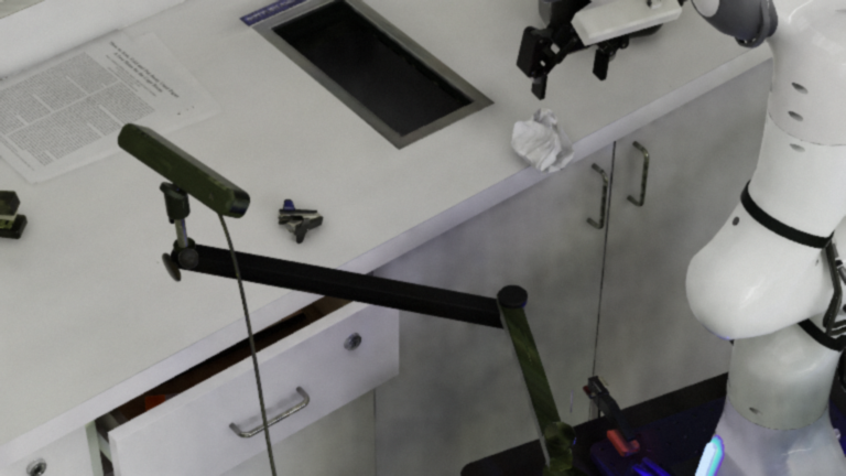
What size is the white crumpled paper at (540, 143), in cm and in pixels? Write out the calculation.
Physical span ≈ 7.9 cm
Edges: (527, 120), (557, 170)
Span in pixels = √((557 - 527)² + (170 - 120)²) = 58 px
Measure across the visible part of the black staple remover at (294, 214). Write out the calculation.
Physical span ≈ 4.8 cm
Edges: (284, 203), (310, 230)
Span in pixels = √((310 - 284)² + (230 - 203)²) = 37 px
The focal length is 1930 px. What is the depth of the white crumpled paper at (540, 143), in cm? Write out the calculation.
Depth = focal length · physical span / span in pixels = 1930 · 7.9 / 58 = 262.9 cm
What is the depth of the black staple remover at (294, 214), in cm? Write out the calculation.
Depth = focal length · physical span / span in pixels = 1930 · 4.8 / 37 = 250.4 cm
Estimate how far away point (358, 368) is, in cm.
249.6
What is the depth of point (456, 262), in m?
2.613
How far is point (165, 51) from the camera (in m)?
2.738
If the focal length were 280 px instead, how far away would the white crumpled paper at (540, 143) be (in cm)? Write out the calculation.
Depth = focal length · physical span / span in pixels = 280 · 7.9 / 58 = 38.1 cm
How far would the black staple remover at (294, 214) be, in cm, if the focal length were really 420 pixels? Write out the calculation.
Depth = focal length · physical span / span in pixels = 420 · 4.8 / 37 = 54.5 cm
